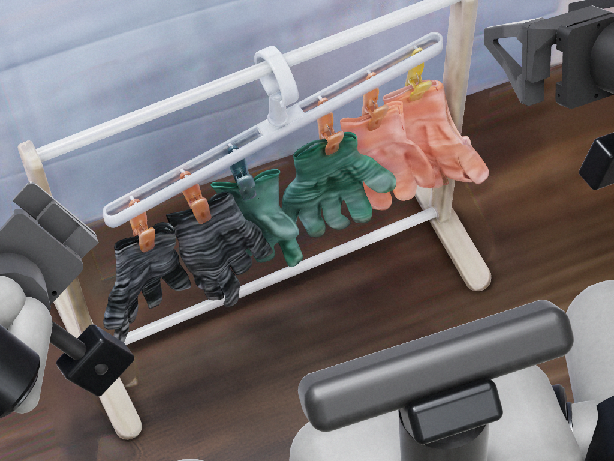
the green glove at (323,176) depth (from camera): 1.79 m
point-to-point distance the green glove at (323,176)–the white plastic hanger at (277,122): 0.13 m
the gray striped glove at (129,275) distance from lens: 1.72 m
